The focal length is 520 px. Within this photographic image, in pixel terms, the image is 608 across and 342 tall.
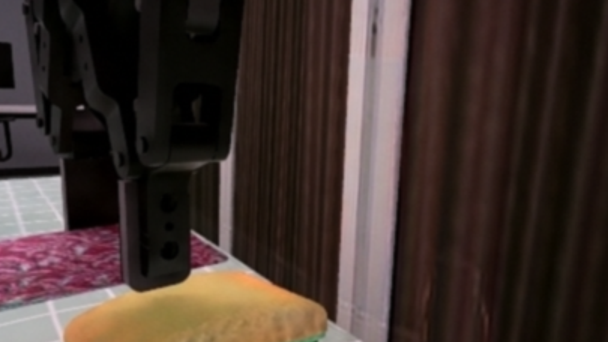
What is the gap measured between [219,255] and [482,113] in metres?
0.265

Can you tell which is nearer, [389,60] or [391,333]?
[389,60]

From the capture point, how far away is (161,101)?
0.142 meters

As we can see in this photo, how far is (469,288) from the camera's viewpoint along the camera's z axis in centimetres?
41.1

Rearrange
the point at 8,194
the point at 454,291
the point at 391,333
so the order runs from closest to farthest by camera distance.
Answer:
the point at 454,291 < the point at 391,333 < the point at 8,194

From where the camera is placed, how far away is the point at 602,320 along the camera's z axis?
34.6cm

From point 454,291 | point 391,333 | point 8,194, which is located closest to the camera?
point 454,291

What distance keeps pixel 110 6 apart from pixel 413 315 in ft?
1.218

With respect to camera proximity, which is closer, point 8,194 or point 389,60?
point 389,60

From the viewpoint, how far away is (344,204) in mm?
480

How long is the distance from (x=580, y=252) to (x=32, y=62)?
0.350 meters

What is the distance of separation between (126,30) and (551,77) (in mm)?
299

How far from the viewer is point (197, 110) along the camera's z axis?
0.978 metres

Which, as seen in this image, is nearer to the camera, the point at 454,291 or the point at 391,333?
the point at 454,291

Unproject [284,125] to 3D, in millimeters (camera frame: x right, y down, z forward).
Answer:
(-23, -57, 661)

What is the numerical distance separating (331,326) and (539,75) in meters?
0.229

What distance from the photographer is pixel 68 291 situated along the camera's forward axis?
6.63 inches

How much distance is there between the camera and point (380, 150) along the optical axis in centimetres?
44.8

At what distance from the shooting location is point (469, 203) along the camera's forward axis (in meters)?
0.405

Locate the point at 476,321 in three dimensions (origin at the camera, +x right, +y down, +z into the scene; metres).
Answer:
(0.142, 0.124, 0.409)

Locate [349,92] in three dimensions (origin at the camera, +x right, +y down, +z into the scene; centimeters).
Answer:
(4.1, -7.0, 46.5)

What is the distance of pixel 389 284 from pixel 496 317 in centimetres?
9.8

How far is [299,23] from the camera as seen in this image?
0.606 metres
